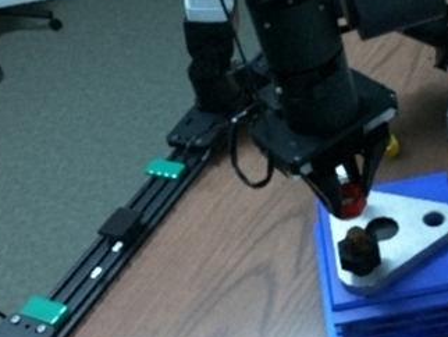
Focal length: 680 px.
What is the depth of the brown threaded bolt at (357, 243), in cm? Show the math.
True size ≈ 2.8 cm
Edges: (354, 225), (359, 256)
Size in pixels = sqrt((359 - 354)^2 + (256 - 225)^2) = 31 px
Depth = focal length * true size / size in pixels = 680 * 2.8 / 31 = 61.4 cm
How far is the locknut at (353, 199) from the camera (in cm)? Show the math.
True size ≈ 3.0 cm
Edges: (352, 219), (354, 185)
Size in pixels = sqrt((354 - 352)^2 + (219 - 185)^2) = 34 px
Depth = focal length * true size / size in pixels = 680 * 3.0 / 34 = 60.0 cm
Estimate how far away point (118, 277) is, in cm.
79.7
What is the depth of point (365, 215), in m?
0.694
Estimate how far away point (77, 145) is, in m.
2.373
